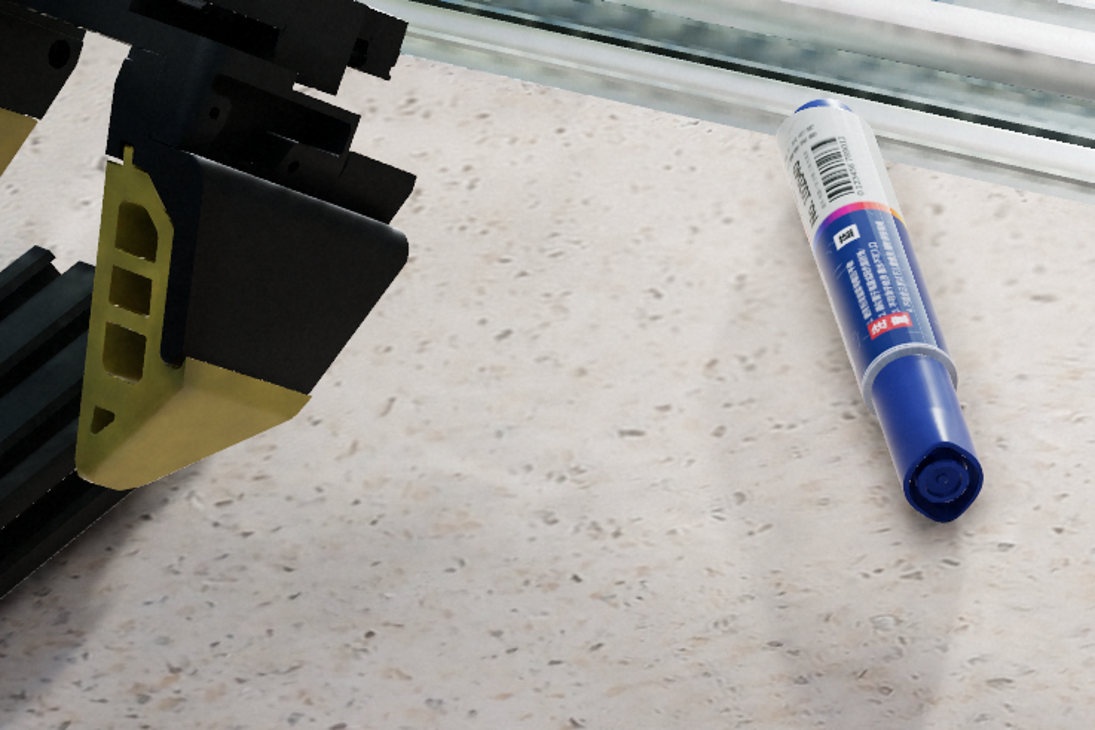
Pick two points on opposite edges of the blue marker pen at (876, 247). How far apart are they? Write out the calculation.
True size ≈ 1.9 cm
Endpoints: (818, 268), (909, 236)
Apparent size = √((909 - 818)² + (268 - 236)²) = 96 px
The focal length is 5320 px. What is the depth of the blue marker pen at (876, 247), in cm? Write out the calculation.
Depth = focal length × true size / apparent size = 5320 × 1.9 / 96 = 105.3 cm
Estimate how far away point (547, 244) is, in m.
1.103
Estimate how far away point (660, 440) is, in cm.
103.8
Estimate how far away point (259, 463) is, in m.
1.064
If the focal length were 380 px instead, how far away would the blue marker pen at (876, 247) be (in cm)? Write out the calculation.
Depth = focal length × true size / apparent size = 380 × 1.9 / 96 = 7.5 cm
